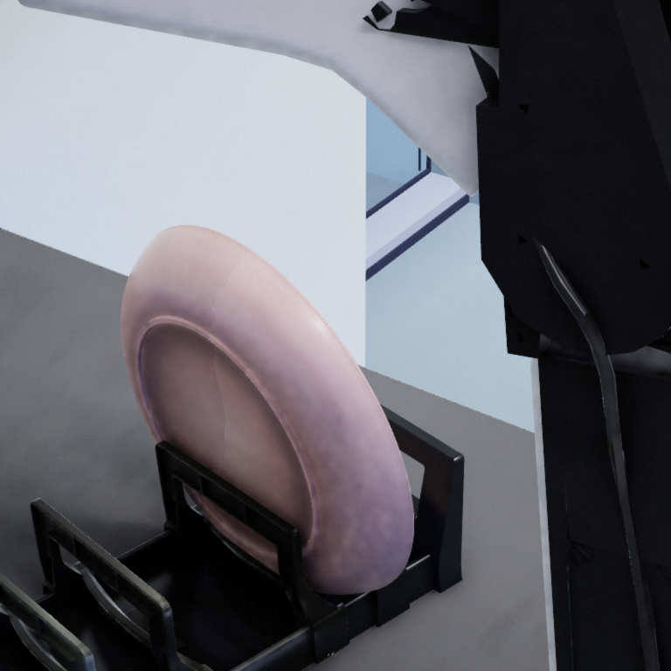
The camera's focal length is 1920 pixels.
Prompt: How far does the camera sit from pixel 527,262 (meters)?
Response: 0.473m

Prompt: how far away is the pink plate @ 222,304 from pixel 379,613
Measure in meters.
Response: 0.190m

Prompt: From this vantage point, how far off is pixel 379,613 (meters)?
Response: 0.934m

Prompt: How far is the pink plate @ 222,304 from where the picture was taken (meters)?
Response: 0.840m

Prompt: When you look at this picture and think about how far things are from the camera, which would you say is nearer, pixel 243,561 or pixel 153,140?
Response: pixel 243,561

